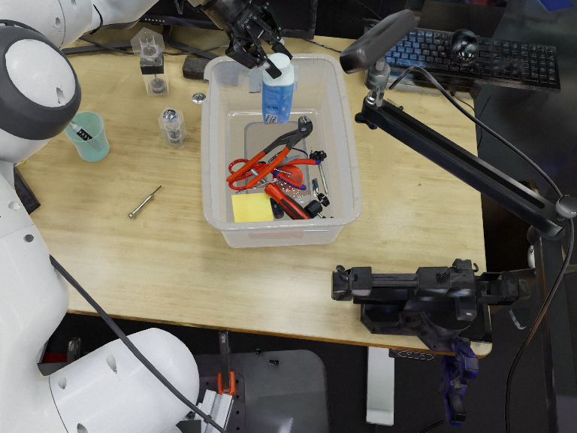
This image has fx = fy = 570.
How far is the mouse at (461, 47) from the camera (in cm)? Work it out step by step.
Real size ≈ 5.9 cm
Endpoints: (450, 47), (478, 47)
Apparent size = 478 - 450 = 28 px
Depth = focal length × real size / apparent size = 570 × 5.9 / 28 = 120.1 cm
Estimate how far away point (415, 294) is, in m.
0.935
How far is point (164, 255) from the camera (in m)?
1.076
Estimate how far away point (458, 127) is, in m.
1.252
